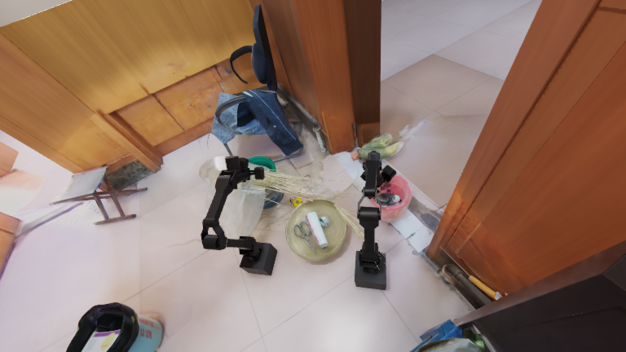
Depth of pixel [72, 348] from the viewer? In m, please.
1.0
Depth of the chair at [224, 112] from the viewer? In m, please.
1.6
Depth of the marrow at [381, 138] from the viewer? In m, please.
1.6
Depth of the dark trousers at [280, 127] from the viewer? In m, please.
1.3
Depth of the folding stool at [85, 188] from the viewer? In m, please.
1.6
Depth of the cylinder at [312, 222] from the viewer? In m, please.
1.3
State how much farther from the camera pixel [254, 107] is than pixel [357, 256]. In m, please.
0.2
